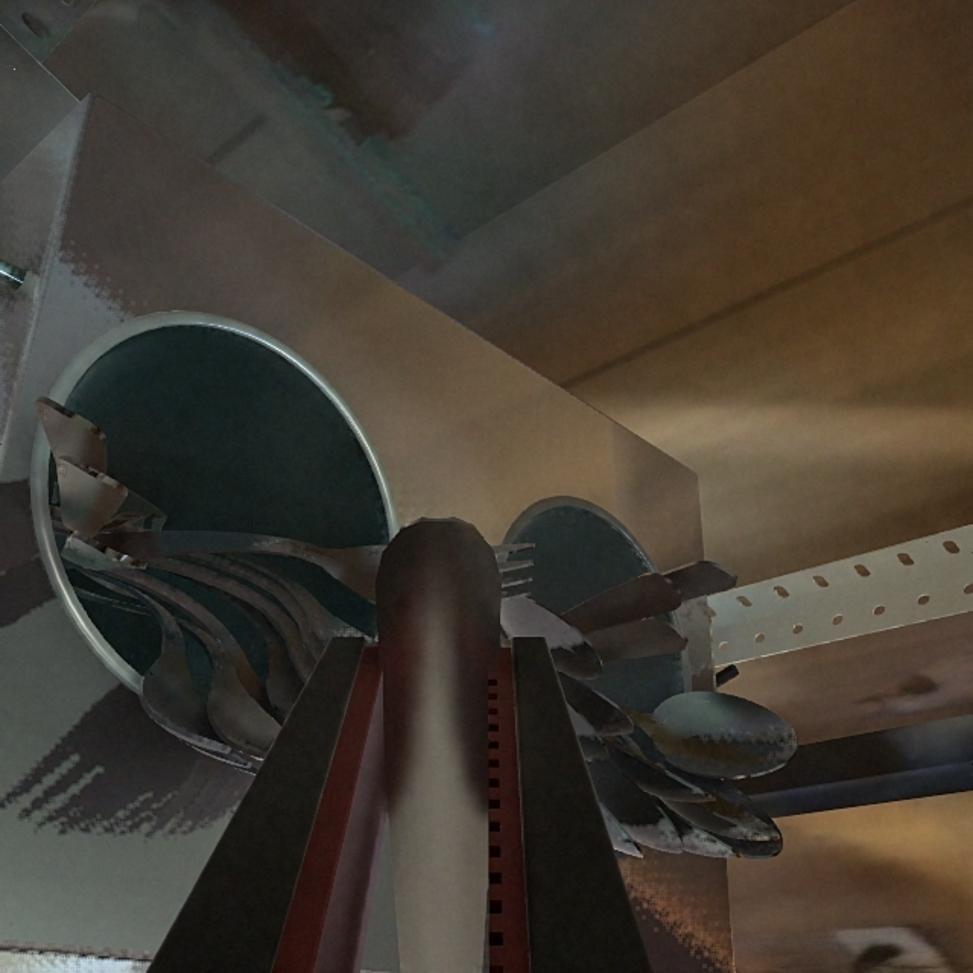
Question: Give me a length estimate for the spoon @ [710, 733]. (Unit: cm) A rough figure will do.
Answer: 6

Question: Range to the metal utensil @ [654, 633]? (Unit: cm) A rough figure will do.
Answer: 35

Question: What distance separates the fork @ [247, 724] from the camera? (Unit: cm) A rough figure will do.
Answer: 27

